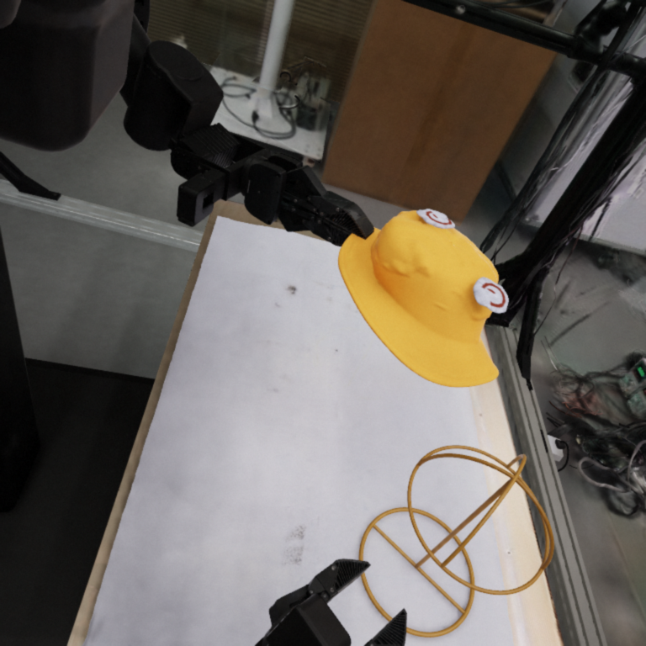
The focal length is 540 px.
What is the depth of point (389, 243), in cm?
56.0
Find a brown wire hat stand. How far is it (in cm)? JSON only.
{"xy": [515, 478], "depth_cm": 52.6}
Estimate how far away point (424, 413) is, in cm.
88.7
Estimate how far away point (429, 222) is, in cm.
58.4
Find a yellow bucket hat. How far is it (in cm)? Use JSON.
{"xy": [439, 290], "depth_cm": 54.4}
